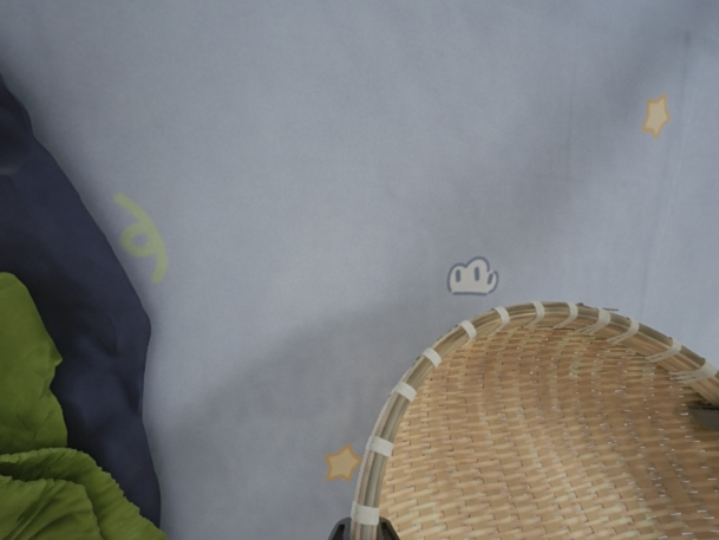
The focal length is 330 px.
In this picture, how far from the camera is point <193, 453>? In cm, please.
23.9 centimeters

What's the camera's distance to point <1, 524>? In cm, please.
13.5 centimeters

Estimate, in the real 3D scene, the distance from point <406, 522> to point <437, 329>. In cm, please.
14.8 centimeters

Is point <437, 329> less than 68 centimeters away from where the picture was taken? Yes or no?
Yes

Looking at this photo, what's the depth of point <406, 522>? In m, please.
0.185 meters

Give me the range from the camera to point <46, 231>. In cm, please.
16.3 centimeters

